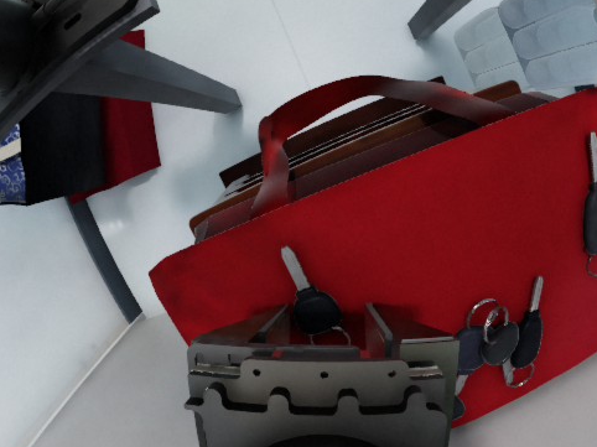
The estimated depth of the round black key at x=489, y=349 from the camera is 173 millimetres.
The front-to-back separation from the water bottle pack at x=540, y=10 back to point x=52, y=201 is 372 millimetres.
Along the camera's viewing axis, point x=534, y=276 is 177 millimetres out.
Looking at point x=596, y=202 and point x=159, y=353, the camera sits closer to point x=596, y=202.
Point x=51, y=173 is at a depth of 462 millimetres.
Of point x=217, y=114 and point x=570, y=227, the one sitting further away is point x=217, y=114.
